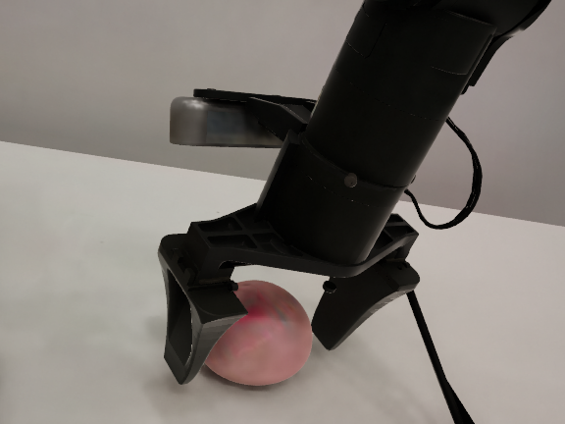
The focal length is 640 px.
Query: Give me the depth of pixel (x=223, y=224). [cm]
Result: 30.1 cm
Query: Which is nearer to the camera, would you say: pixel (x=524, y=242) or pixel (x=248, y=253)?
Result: pixel (x=248, y=253)
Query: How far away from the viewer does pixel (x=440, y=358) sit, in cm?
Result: 43.4 cm
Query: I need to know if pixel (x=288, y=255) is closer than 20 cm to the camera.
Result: no
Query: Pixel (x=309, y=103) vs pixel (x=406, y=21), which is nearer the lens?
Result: pixel (x=406, y=21)
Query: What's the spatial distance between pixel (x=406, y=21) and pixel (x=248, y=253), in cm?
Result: 11.9 cm
